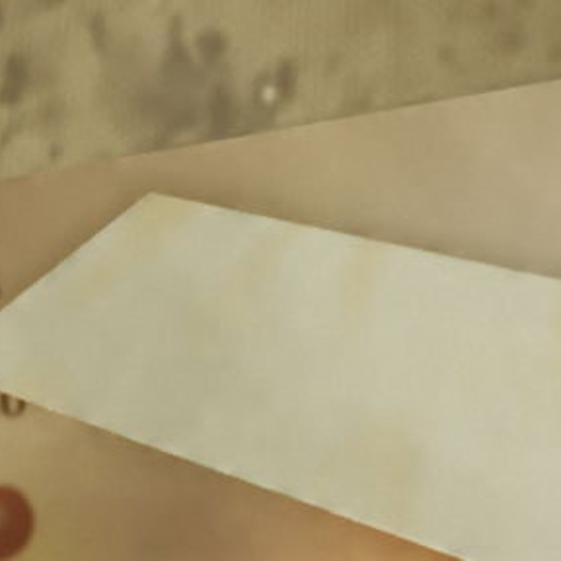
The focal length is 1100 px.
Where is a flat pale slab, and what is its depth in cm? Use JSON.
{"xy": [374, 388], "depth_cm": 21.1}
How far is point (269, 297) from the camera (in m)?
0.222
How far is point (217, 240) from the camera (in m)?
0.228
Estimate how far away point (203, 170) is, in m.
0.235
